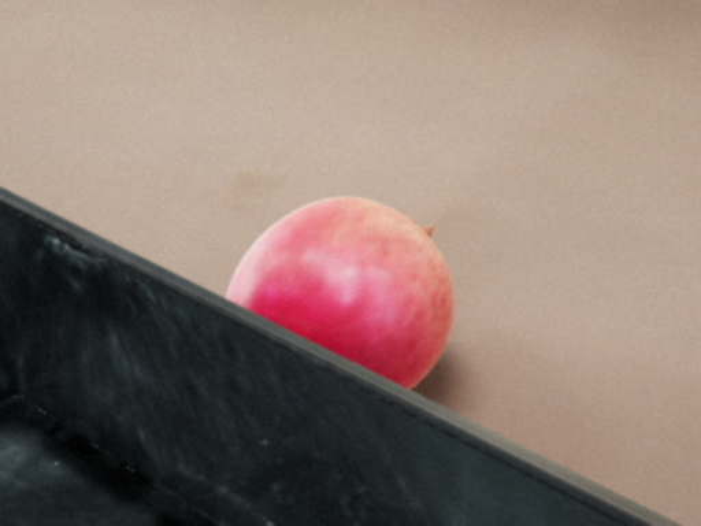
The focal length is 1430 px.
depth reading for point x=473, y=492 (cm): 35.3
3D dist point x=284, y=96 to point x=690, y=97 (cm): 19.4
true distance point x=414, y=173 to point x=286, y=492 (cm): 22.8
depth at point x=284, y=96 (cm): 69.6
